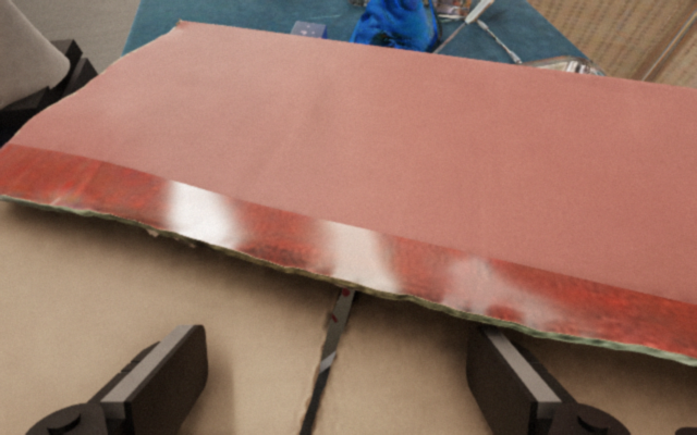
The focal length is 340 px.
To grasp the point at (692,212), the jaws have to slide right.
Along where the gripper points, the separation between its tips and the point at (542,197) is 0.7 inches.
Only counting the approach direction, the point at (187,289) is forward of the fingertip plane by 0.6 inches.
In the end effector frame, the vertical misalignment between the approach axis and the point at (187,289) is 0.5 inches up.
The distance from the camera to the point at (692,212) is 4.7 inches.
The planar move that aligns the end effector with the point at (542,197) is 3.0 inches right and 1.9 inches up.
